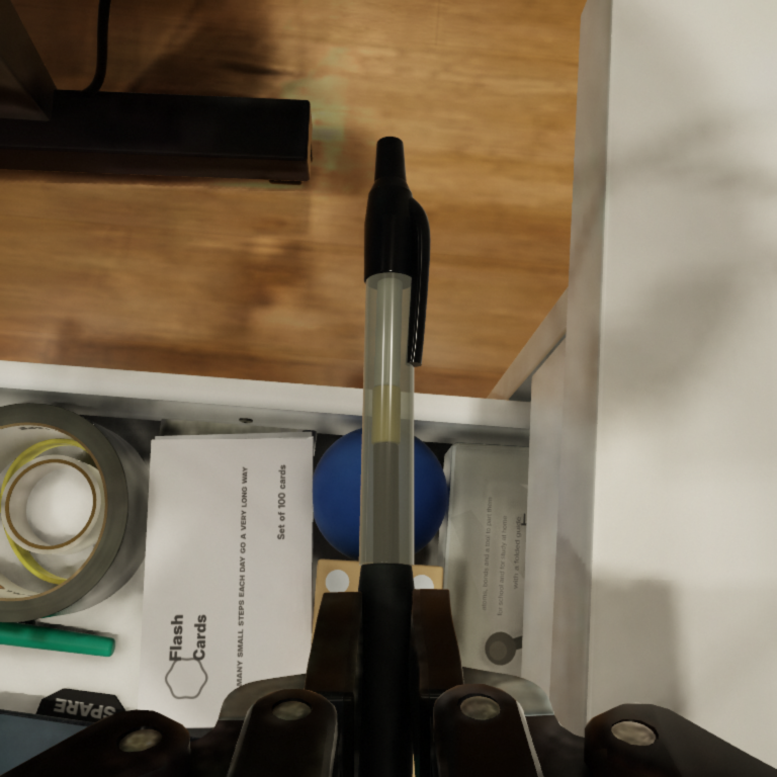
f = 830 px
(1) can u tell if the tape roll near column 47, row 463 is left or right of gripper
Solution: left
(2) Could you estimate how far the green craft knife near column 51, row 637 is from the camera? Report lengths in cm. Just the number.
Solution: 39.9
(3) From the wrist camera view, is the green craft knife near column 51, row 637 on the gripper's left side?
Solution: Yes.
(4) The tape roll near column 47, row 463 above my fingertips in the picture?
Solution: Yes.
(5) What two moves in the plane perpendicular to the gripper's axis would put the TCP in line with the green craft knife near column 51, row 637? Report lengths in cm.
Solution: left: 16.1, down: 11.7
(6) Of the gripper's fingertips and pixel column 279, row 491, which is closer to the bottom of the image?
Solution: The gripper's fingertips.
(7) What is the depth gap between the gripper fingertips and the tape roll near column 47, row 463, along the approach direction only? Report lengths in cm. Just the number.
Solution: 25.1
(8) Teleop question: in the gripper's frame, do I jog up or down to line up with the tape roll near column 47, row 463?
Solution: down
